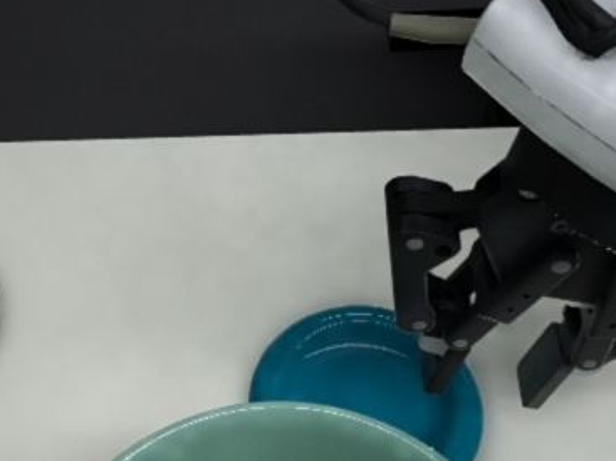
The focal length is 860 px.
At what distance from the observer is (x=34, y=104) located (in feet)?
5.44

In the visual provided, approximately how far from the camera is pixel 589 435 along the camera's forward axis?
0.40m

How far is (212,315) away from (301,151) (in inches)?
4.87

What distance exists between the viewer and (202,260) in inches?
17.93

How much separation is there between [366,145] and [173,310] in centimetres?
15.7

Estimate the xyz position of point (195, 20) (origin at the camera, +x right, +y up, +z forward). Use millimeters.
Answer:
(-242, 450, 1819)

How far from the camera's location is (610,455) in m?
0.39

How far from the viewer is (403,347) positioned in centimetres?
41.4

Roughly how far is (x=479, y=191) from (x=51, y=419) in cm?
23.1

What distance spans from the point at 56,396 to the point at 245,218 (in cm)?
14.0

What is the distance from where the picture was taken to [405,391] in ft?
1.33

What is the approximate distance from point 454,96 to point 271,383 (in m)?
1.34

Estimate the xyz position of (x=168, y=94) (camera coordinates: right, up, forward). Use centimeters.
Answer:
(-27.5, 26.9, 167.3)

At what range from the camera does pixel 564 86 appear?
17.7 cm

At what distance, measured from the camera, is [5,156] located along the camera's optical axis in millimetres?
504

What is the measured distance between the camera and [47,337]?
42.5 centimetres

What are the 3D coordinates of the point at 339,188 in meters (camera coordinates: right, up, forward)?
(0.018, 0.024, 0.488)
